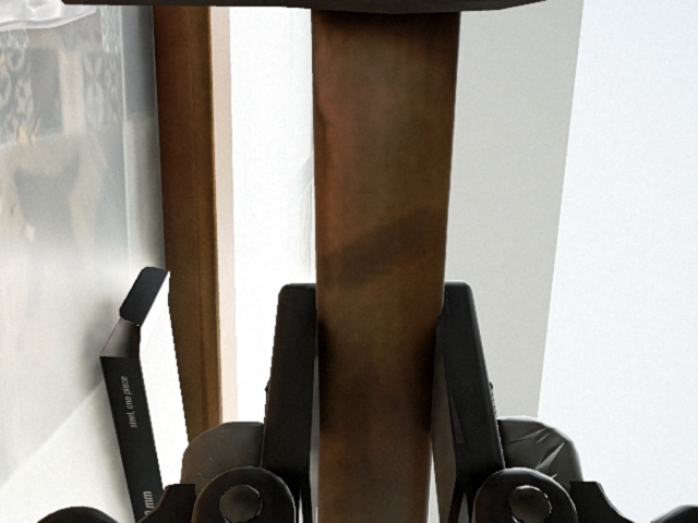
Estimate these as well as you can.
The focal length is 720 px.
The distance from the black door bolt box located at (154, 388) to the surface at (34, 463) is 9 cm.
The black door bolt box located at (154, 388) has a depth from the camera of 36 cm.
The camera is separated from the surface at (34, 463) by 28 cm.
